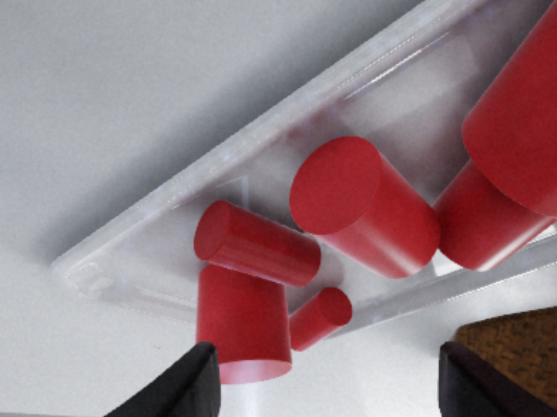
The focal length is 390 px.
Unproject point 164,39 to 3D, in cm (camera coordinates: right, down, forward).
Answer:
(-2.9, -4.4, 10.3)

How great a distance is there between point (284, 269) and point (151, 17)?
0.099 meters

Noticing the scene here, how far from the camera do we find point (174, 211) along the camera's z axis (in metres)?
0.159

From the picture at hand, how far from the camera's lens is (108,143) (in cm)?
13.1

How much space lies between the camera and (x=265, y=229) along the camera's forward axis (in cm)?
15.2

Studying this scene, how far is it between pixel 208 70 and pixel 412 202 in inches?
2.95

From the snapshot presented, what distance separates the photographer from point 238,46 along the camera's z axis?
4.15 inches

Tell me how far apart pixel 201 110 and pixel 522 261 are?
200 mm

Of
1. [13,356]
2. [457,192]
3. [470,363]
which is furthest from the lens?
[13,356]

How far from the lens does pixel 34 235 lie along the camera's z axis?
0.561 feet

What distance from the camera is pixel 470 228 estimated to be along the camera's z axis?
133mm

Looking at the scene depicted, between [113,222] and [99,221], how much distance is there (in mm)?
22

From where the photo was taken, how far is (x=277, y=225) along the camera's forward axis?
15.9 centimetres

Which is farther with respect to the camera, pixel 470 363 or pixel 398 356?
pixel 398 356

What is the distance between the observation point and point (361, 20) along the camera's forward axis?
0.101 metres

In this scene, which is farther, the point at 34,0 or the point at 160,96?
the point at 160,96

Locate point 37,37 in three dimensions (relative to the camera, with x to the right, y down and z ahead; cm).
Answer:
(-5.9, -4.2, 10.1)

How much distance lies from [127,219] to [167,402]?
0.254ft

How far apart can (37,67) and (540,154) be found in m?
0.129

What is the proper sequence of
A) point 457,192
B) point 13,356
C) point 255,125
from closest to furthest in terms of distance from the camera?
point 255,125
point 457,192
point 13,356

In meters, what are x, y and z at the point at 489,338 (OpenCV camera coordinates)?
(0.173, 0.107, 0.309)

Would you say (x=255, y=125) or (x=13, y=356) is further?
(x=13, y=356)

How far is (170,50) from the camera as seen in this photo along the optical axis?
0.346 ft
